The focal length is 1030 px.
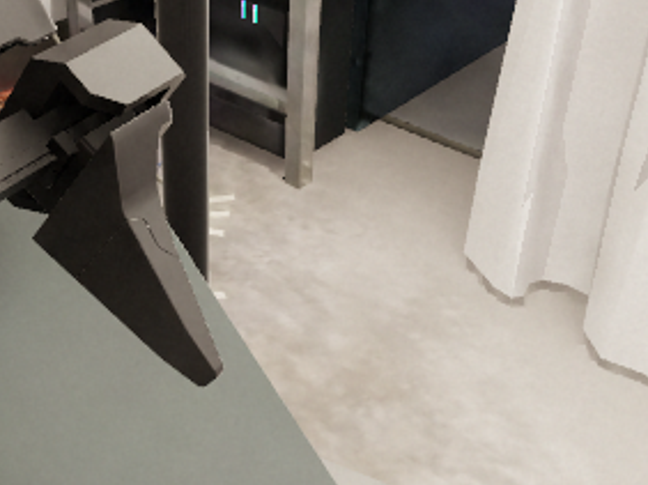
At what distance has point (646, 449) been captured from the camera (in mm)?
1963

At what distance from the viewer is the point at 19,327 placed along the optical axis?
1.203 feet

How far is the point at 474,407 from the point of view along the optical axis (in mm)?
2025

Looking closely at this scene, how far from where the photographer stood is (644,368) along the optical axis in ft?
6.897

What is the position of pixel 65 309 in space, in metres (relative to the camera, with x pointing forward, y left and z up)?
(0.387, 0.098, -0.025)

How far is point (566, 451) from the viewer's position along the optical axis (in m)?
1.943

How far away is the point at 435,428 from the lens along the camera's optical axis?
1969mm

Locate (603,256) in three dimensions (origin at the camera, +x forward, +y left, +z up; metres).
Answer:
(2.103, -0.551, -0.032)

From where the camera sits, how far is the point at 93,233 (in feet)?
0.986

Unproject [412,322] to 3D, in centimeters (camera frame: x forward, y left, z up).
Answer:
(223.6, -18.9, -17.5)

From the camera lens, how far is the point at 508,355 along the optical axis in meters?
2.168

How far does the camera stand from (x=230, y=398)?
44.8 centimetres
